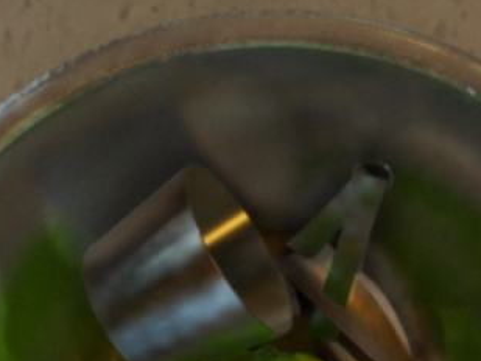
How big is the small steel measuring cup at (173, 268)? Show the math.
Real size ≈ 4.4 cm
Edges: (137, 207), (227, 356)
Size in the image = √((227 − 137)² + (356 − 207)²) = 174 px
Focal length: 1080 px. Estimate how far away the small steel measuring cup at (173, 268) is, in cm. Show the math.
Depth = focal length × real size / size in the image = 1080 × 4.4 / 174 = 27.3 cm
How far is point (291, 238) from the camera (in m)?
0.300
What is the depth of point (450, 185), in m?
0.281
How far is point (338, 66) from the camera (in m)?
0.242
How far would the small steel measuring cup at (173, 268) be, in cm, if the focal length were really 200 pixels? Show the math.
Depth = focal length × real size / size in the image = 200 × 4.4 / 174 = 5.1 cm
